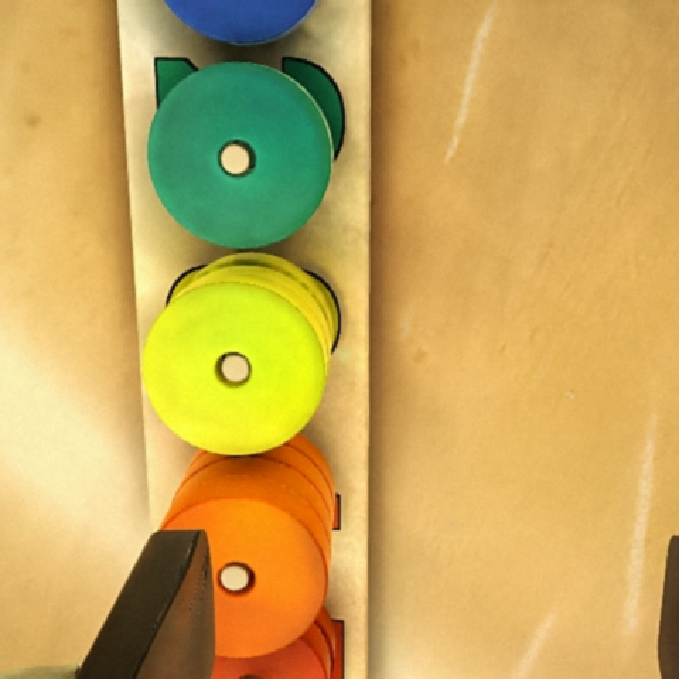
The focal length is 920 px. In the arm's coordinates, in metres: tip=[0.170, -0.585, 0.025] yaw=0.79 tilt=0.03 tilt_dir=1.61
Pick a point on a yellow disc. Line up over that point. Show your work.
Yellow disc: pixel (275, 396)
Spot straight below the gripper: (405, 362)
Offset right in the picture ~ -0.028 m
Offset up in the picture ~ 0.006 m, ignoring height (the point only appears below the landing spot because of the viewpoint)
Picture right, in the arm's axes = (cos(yaw), sin(yaw)) = (cos(0.79), sin(0.79)) = (0.704, 0.710)
Picture up, in the arm's axes = (-sin(yaw), cos(yaw)) = (-0.710, 0.704)
Move = offset right * picture right + offset up * picture up = -0.028 * (0.704, 0.710) + 0.006 * (-0.710, 0.704) = (-0.024, -0.016) m
New position = tip + move = (0.170, -0.585) + (-0.024, -0.016) = (0.146, -0.601) m
Distance to move = sqrt((-0.024)**2 + (-0.016)**2) = 0.029 m
Lined up before the move (within 0.02 m)? 0.029 >= 0.02, so no
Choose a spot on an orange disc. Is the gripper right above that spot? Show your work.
Orange disc: pixel (227, 468)
Spot straight below the gripper: (405, 362)
Offset right in the picture ~ -0.039 m
Offset up in the picture ~ -0.012 m
Picture right, in the arm's axes = (cos(yaw), sin(yaw)) = (cos(0.79), sin(0.79)) = (0.704, 0.710)
Picture up, in the arm's axes = (-sin(yaw), cos(yaw)) = (-0.710, 0.704)
Move = offset right * picture right + offset up * picture up = -0.039 * (0.704, 0.710) + (-0.012) * (-0.710, 0.704) = (-0.019, -0.036) m
New position = tip + move = (0.170, -0.585) + (-0.019, -0.036) = (0.151, -0.621) m
Distance to move = sqrt((-0.019)**2 + (-0.036)**2) = 0.041 m
Lined up (within 0.02 m)? 0.041 >= 0.02, so no
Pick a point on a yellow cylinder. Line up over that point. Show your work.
Yellow cylinder: pixel (289, 268)
Spot straight below the gripper: (405, 362)
Offset right in the picture ~ -0.027 m
Offset up in the picture ~ 0.027 m
Picture right, in the arm's axes = (cos(yaw), sin(yaw)) = (cos(0.79), sin(0.79)) = (0.704, 0.710)
Picture up, in the arm's axes = (-sin(yaw), cos(yaw)) = (-0.710, 0.704)
Move = offset right * picture right + offset up * picture up = -0.027 * (0.704, 0.710) + 0.027 * (-0.710, 0.704) = (-0.038, 0.000) m
New position = tip + move = (0.170, -0.585) + (-0.038, 0.000) = (0.132, -0.585) m
Distance to move = sqrt((-0.038)**2 + 0.000**2) = 0.038 m
Lined up before the move (within 0.02 m)? 0.038 >= 0.02, so no
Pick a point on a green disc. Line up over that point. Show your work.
Green disc: pixel (200, 118)
Spot straight below the gripper: (405, 362)
Offset right in the picture ~ -0.042 m
Offset up in the picture ~ 0.060 m
Picture right, in the arm's axes = (cos(yaw), sin(yaw)) = (cos(0.79), sin(0.79)) = (0.704, 0.710)
Picture up, in the arm's axes = (-sin(yaw), cos(yaw)) = (-0.710, 0.704)
Move = offset right * picture right + offset up * picture up = -0.042 * (0.704, 0.710) + 0.060 * (-0.710, 0.704) = (-0.072, 0.012) m
New position = tip + move = (0.170, -0.585) + (-0.072, 0.012) = (0.098, -0.573) m
Distance to move = sqrt((-0.072)**2 + 0.012**2) = 0.073 m
Lined up before the move (within 0.02 m)? 0.073 >= 0.02, so no
